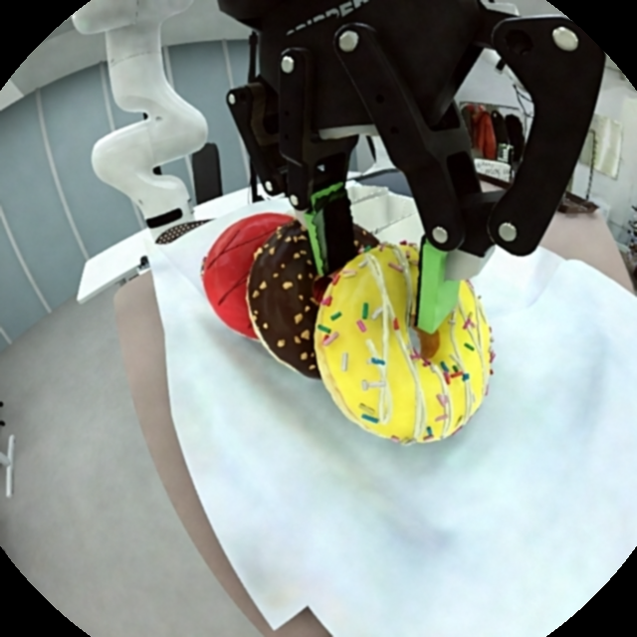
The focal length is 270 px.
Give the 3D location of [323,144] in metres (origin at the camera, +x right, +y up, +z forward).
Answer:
(0.002, 0.064, 0.086)

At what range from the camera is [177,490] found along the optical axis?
0.12 metres

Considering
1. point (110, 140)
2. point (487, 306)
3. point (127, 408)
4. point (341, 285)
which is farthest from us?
point (127, 408)

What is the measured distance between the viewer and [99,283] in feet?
2.53

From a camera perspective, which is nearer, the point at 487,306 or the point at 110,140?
the point at 487,306

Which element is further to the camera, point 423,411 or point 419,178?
point 423,411

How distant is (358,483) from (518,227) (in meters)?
0.11

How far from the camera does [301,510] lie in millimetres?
86

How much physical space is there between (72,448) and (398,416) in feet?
6.09

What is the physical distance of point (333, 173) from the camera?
0.361 ft

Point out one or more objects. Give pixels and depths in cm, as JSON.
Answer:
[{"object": "donut", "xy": [460, 354], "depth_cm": 11.1}]

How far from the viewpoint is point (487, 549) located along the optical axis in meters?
0.06

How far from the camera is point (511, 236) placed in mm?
50

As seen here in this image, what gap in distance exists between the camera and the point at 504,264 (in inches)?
8.83

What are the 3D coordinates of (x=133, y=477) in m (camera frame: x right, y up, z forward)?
(-0.856, -0.736, 0.891)

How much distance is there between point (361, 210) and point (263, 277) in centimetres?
15.8

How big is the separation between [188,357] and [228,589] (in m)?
0.14

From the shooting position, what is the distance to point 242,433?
0.379ft
